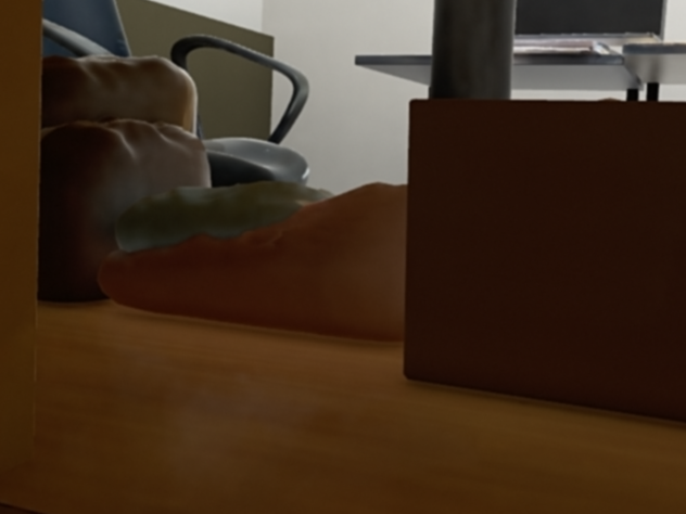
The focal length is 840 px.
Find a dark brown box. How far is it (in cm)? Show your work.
Position in the image: (561, 220)
Edges: (652, 417), (658, 101)
Size in the image = √((658 - 652)² + (417 - 101)²) = 316 px
Actual size ≈ 21.6 cm
Distance from the camera = focal length · actual size / size in the image = 840 · 21.6 / 316 = 57.4 cm
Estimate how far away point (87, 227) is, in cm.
88.2
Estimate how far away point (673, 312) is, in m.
0.563
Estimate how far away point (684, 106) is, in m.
0.548
